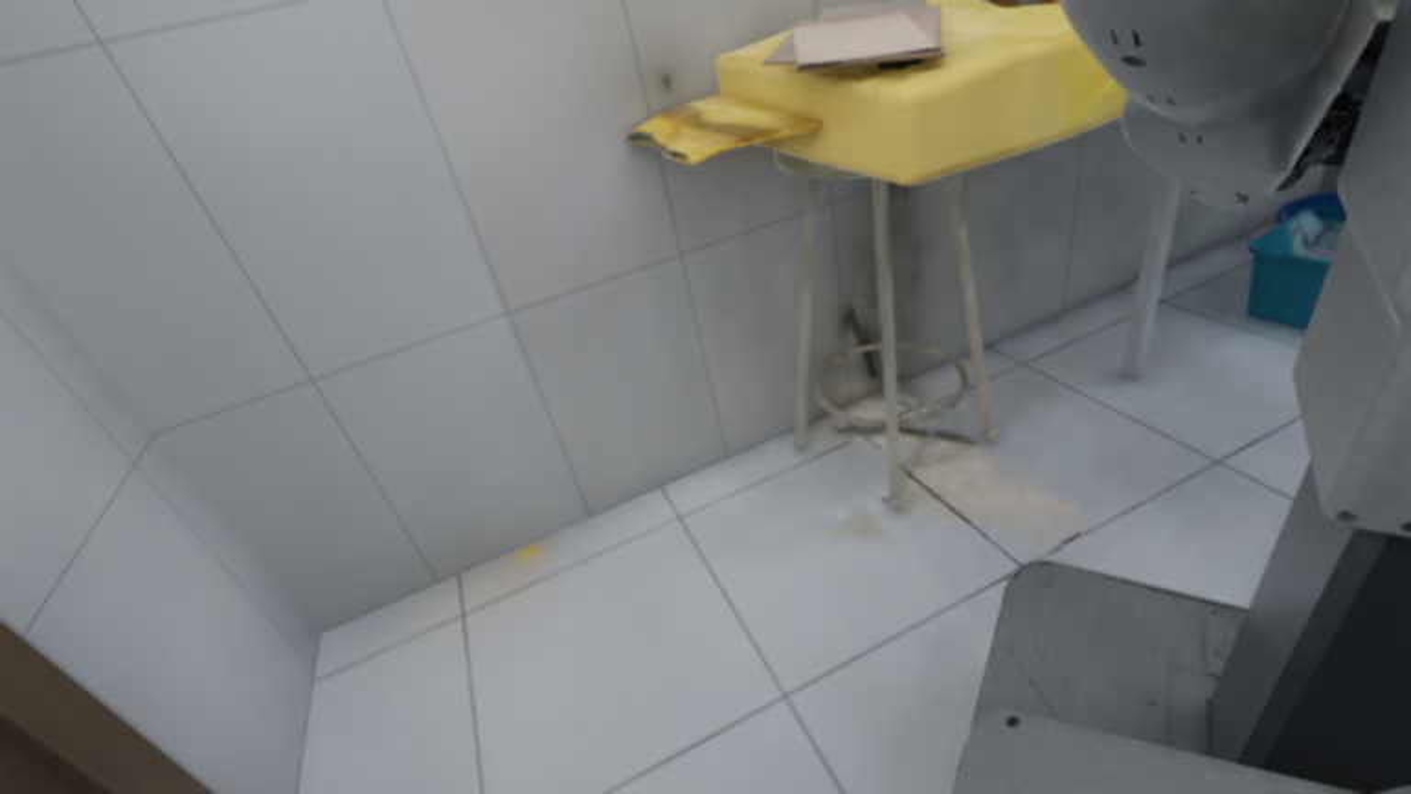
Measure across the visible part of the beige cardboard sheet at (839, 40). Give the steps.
Real size: about 15.5 cm
Endpoints: (795, 47), (921, 29)
Size in pixels = sqrt((921 - 795)^2 + (47 - 29)^2) = 127 px
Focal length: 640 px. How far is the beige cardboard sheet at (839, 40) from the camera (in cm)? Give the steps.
Distance = focal length * real size / size in pixels = 640 * 15.5 / 127 = 78.1 cm
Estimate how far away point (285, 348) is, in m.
1.001
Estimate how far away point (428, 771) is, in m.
0.968
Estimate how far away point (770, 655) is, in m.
1.017
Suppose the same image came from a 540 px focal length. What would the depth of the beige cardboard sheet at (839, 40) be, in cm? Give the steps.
Distance = focal length * real size / size in pixels = 540 * 15.5 / 127 = 65.9 cm
